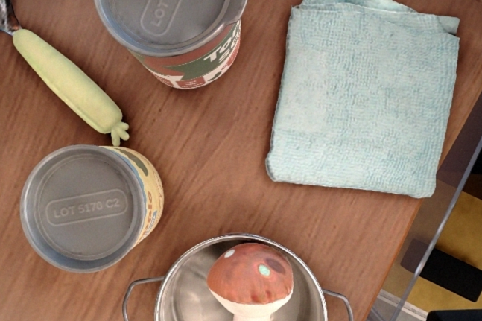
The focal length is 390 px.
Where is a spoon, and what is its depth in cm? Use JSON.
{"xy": [45, 61], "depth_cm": 24.3}
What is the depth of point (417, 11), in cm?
24.5
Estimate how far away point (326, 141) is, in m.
0.241
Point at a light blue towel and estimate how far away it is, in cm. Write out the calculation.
Pixel: (331, 114)
Endpoints: (280, 82), (449, 110)
Apparent size = sqrt((449 - 280)**2 + (110 - 82)**2) = 171 px
Real size ~ 10.4 cm
Depth = focal length * real size / apparent size = 390 * 10.4 / 171 = 23.7 cm
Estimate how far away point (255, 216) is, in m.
0.253
